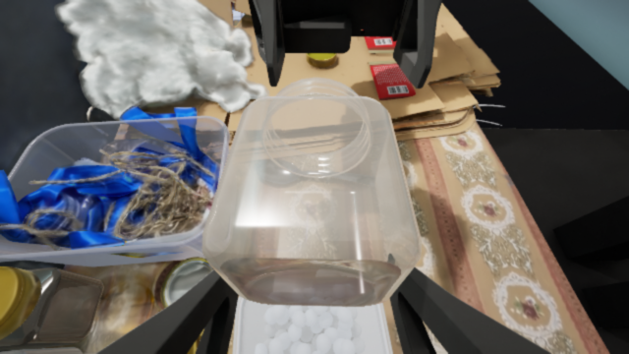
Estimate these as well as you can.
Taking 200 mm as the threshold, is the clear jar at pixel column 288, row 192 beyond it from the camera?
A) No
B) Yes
A
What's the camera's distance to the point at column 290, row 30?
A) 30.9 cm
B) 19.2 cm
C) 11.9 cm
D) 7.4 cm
B
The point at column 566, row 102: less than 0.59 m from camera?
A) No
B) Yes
A
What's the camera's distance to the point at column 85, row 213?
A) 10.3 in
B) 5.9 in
A
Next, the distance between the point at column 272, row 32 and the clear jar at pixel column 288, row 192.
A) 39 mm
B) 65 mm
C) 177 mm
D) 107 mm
D
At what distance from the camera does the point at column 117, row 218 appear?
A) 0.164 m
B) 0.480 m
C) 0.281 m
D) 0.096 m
C
